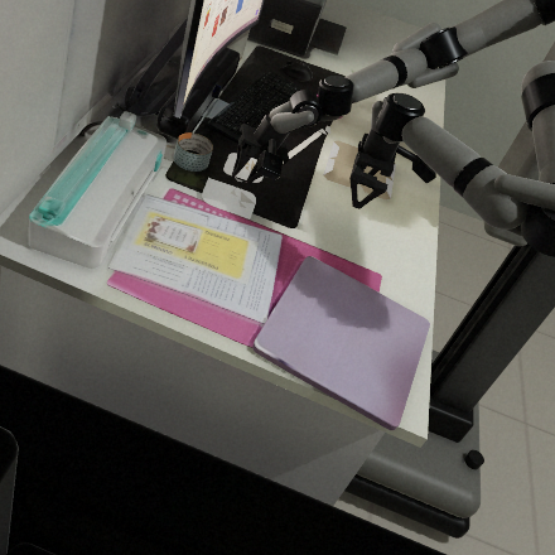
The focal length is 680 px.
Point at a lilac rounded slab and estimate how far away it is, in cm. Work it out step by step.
Position in the image: (333, 348)
Edges: (279, 300), (413, 377)
Size in the image = √((413 - 279)² + (377 - 300)²) = 155 px
Real size ≈ 24.9 cm
Depth = focal length × real size / size in the image = 680 × 24.9 / 155 = 109.2 cm
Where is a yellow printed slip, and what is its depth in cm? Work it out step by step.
Position in the image: (211, 249)
Edges: (138, 228), (253, 264)
Size in the image = √((253 - 138)² + (264 - 228)²) = 121 px
Real size ≈ 21.8 cm
Depth = focal length × real size / size in the image = 680 × 21.8 / 121 = 122.5 cm
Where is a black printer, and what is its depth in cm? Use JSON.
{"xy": [300, 32], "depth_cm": 191.8}
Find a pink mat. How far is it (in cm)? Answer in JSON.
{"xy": [151, 295], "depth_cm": 111.4}
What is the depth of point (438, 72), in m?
1.366
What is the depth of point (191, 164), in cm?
139.5
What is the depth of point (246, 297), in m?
1.161
